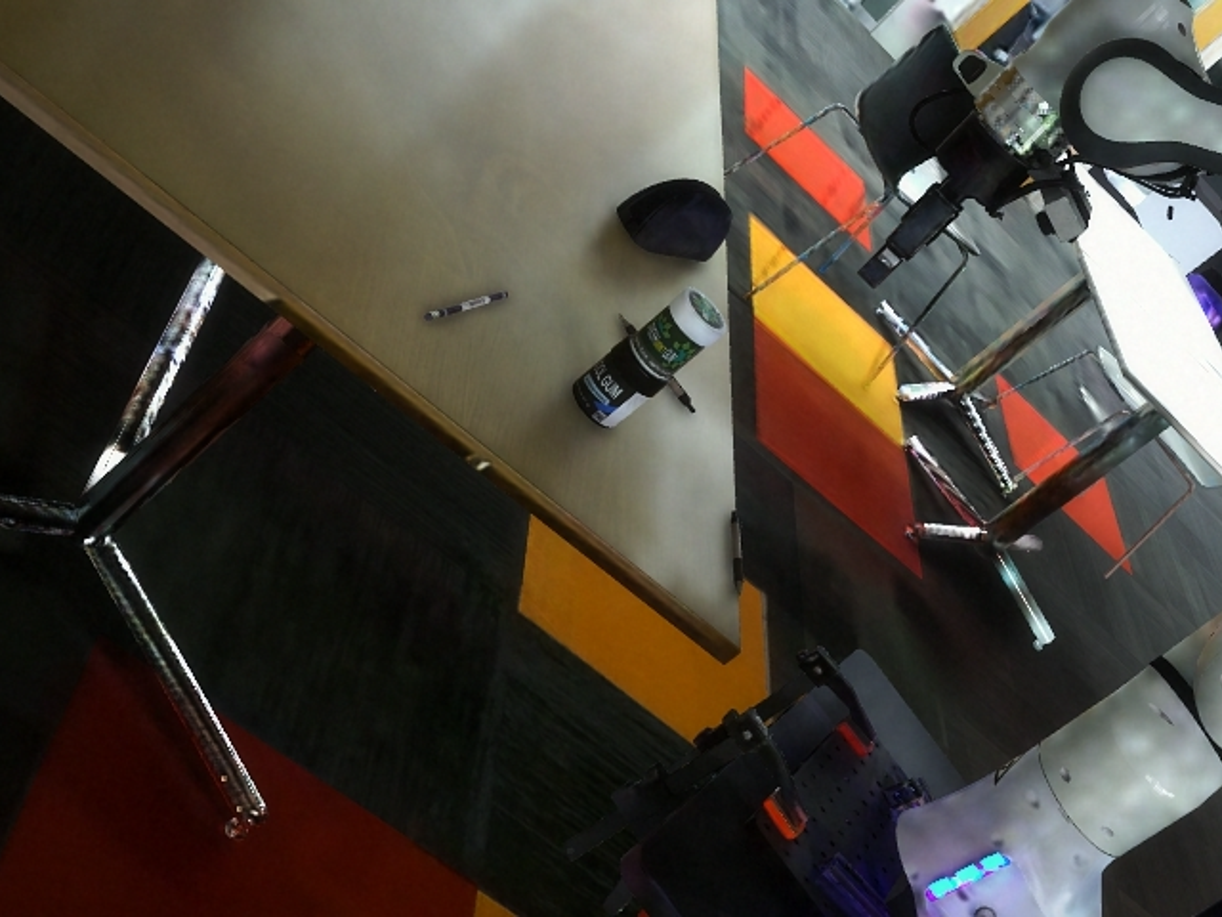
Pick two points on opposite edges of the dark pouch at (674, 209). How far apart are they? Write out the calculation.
Physical span ≈ 9.7 cm
Endpoints: (667, 255), (680, 179)
Span in pixels = √((680 − 667)² + (255 − 179)²) = 77 px
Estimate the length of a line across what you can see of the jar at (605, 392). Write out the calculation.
Physical span ≈ 6.2 cm
Endpoints: (587, 370), (626, 417)
Span in pixels = √((626 − 587)² + (417 − 370)²) = 61 px
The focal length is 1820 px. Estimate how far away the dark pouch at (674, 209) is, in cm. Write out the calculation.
Distance = focal length × physical span ÷ span in pixels = 1820 × 9.7 ÷ 77 = 229.3 cm
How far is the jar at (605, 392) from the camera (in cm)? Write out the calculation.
Distance = focal length × physical span ÷ span in pixels = 1820 × 6.2 ÷ 61 = 185.0 cm
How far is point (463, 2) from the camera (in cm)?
231.3
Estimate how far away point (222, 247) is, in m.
1.544
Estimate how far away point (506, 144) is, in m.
2.137
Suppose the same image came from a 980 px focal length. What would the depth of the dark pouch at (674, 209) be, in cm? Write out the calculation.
Distance = focal length × physical span ÷ span in pixels = 980 × 9.7 ÷ 77 = 123.5 cm
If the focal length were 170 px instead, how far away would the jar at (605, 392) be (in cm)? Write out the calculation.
Distance = focal length × physical span ÷ span in pixels = 170 × 6.2 ÷ 61 = 17.3 cm
